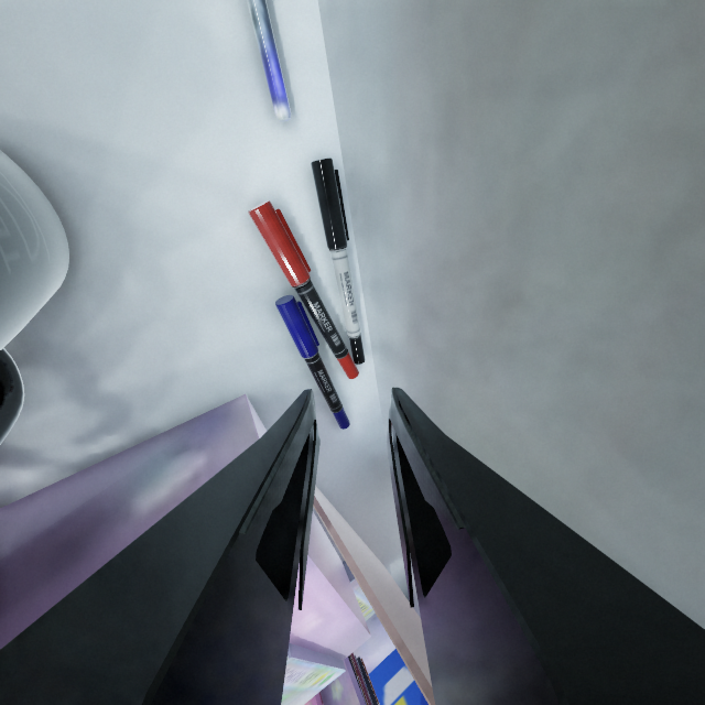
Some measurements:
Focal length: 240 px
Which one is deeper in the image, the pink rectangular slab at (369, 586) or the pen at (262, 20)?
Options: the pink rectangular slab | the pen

the pink rectangular slab

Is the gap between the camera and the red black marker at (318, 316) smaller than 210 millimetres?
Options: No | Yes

Yes

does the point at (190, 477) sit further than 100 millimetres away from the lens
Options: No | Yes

Yes

